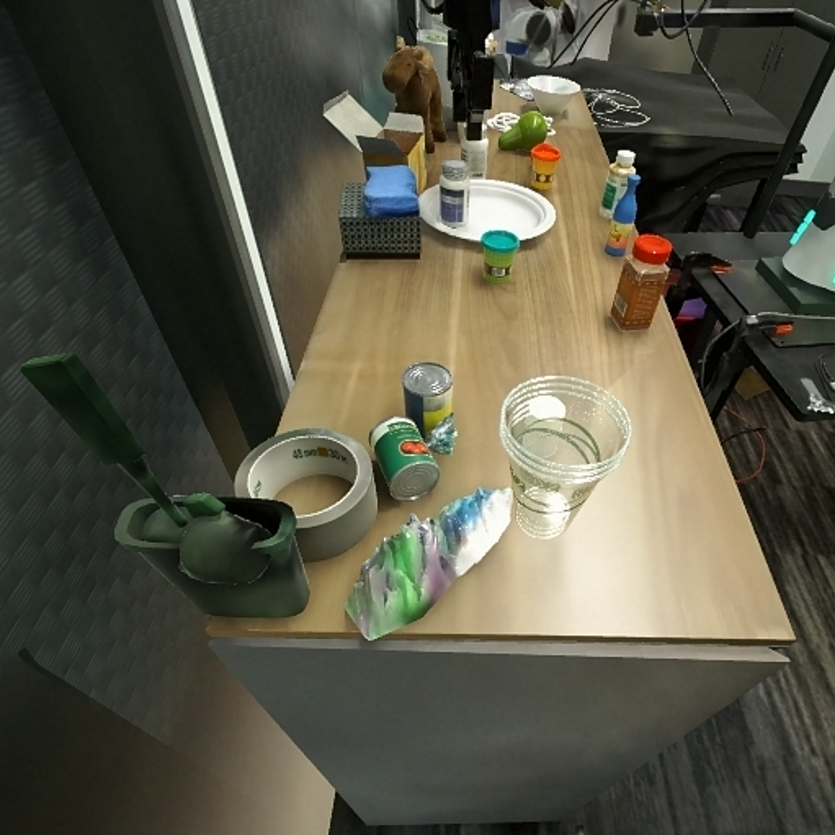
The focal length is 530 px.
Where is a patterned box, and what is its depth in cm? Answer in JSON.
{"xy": [360, 237], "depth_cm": 70.8}
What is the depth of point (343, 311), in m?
0.65
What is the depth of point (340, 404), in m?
0.55
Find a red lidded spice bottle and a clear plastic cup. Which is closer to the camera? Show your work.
Red lidded spice bottle: pixel (642, 304), depth ≈ 64.3 cm
Clear plastic cup: pixel (564, 430), depth ≈ 43.5 cm
Comparison: 43.5 < 64.3
Answer: clear plastic cup
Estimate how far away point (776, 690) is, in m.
1.47
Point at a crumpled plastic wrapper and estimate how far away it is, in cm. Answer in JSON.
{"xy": [420, 569], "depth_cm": 39.4}
